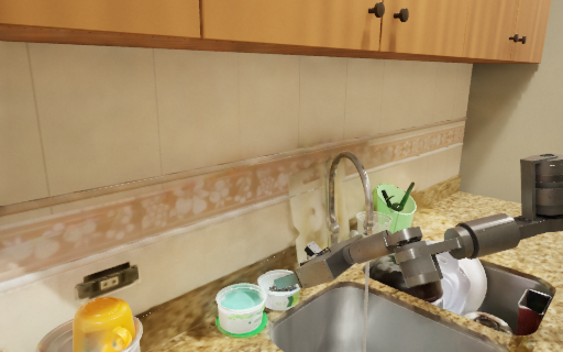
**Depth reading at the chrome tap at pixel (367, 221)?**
92 cm

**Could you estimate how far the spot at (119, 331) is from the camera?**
58 cm

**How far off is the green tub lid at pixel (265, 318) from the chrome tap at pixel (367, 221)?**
33 cm

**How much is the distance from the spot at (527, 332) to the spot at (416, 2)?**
88 cm

